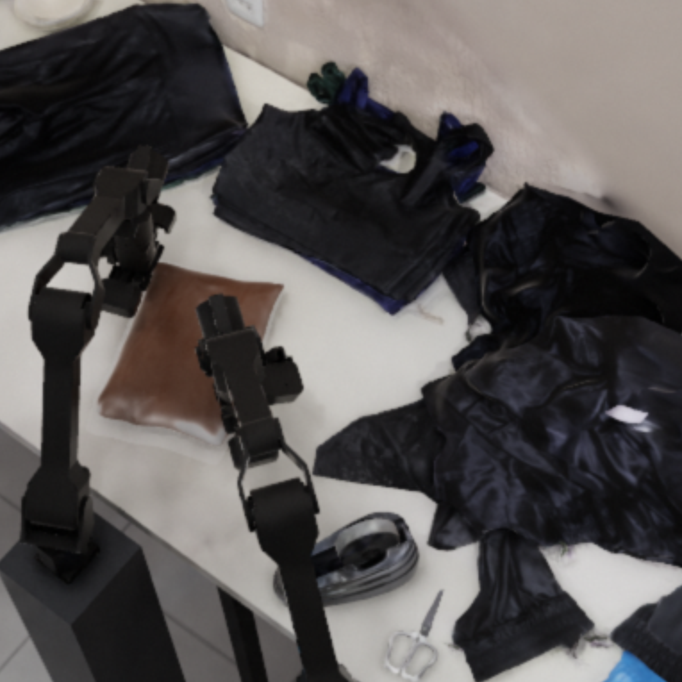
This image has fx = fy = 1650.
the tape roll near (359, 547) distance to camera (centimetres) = 212
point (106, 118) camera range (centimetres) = 256
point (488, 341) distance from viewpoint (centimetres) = 232
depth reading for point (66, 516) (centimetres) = 210
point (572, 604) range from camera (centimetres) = 212
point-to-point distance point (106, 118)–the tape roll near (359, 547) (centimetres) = 85
